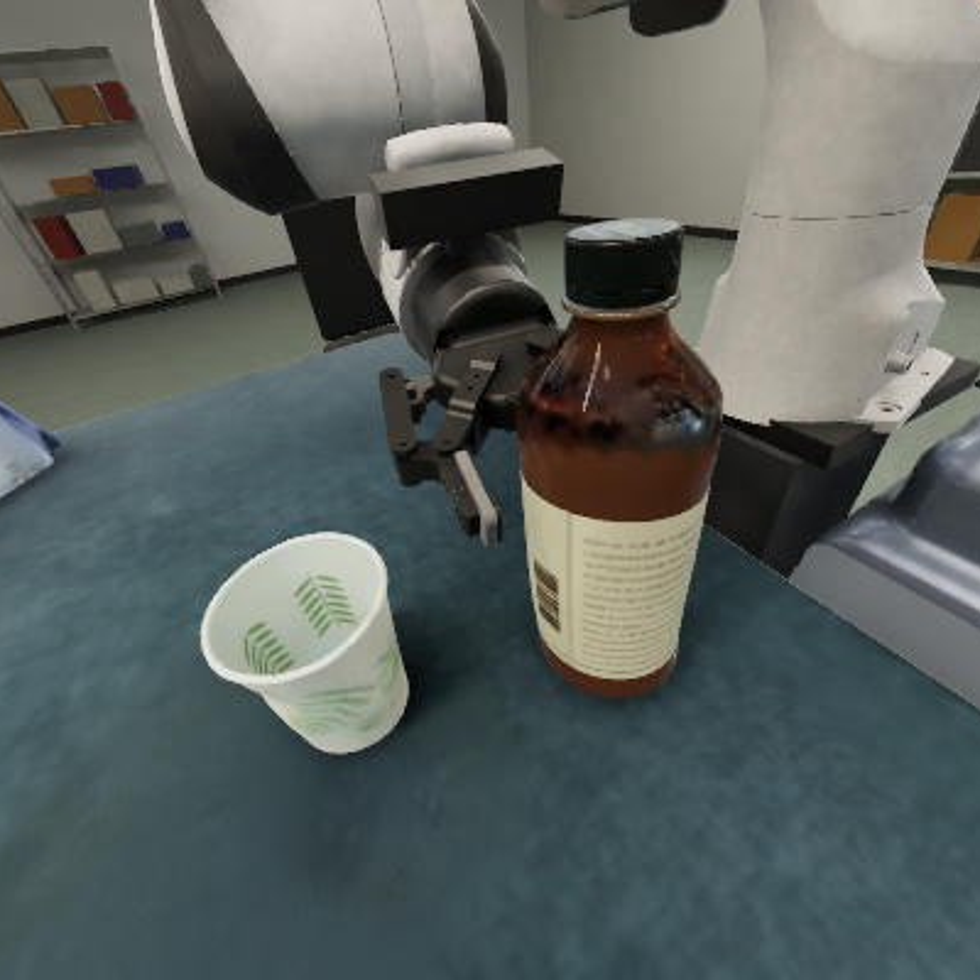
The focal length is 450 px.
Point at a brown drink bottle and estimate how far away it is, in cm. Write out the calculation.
Pixel: (621, 589)
Edge pixels: (522, 494), (708, 494)
Size in the image = 708 - 522 = 186 px
True size ≈ 6.1 cm
Distance = focal length * true size / size in the image = 450 * 6.1 / 186 = 14.8 cm
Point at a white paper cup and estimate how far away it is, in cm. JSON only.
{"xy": [324, 679], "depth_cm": 16.4}
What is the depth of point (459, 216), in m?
0.219
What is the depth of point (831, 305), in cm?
30.8
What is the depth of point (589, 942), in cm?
15.4
